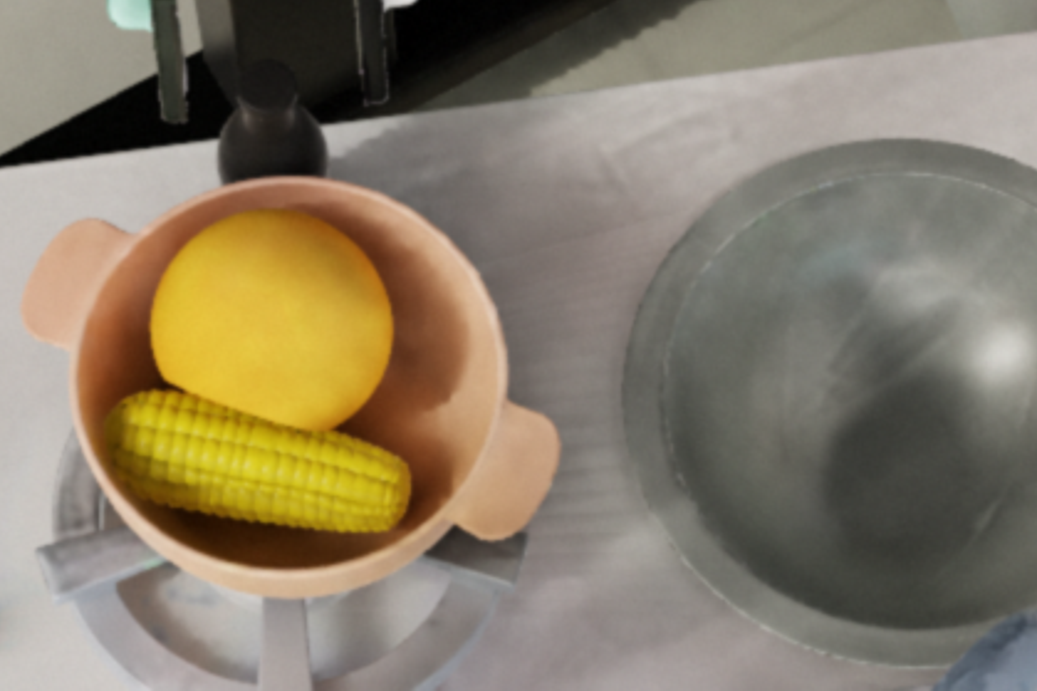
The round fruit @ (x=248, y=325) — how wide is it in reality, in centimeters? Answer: 7
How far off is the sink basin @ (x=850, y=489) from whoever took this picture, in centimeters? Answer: 151
